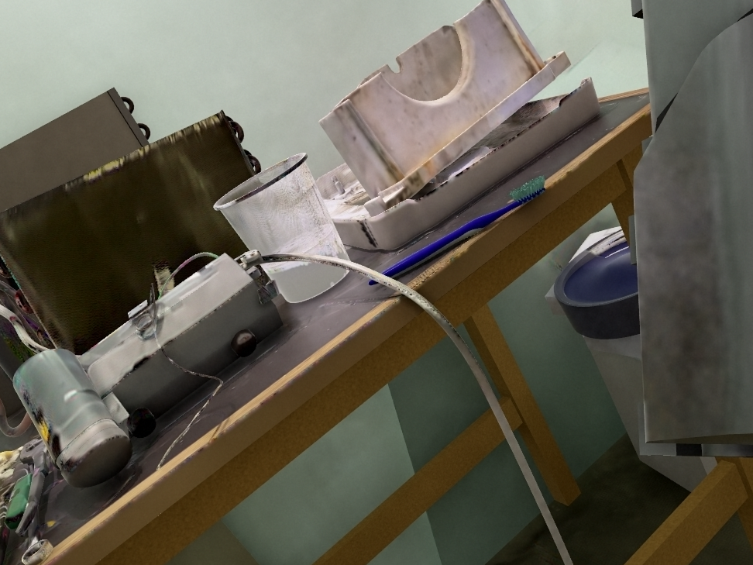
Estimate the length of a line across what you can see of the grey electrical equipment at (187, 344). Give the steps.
Physical size ~ 24.7 cm
Opposite edges: (41, 436), (278, 288)
Size in pixels = sqrt((278 - 41)**2 + (436 - 288)**2) = 279 px
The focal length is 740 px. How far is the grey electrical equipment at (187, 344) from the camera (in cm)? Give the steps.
Depth = focal length * physical size / size in pixels = 740 * 24.7 / 279 = 65.5 cm
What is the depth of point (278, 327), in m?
0.741
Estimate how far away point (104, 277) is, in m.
0.781
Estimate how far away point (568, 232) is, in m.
0.807
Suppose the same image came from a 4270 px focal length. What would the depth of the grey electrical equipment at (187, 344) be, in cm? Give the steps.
Depth = focal length * physical size / size in pixels = 4270 * 24.7 / 279 = 378.0 cm
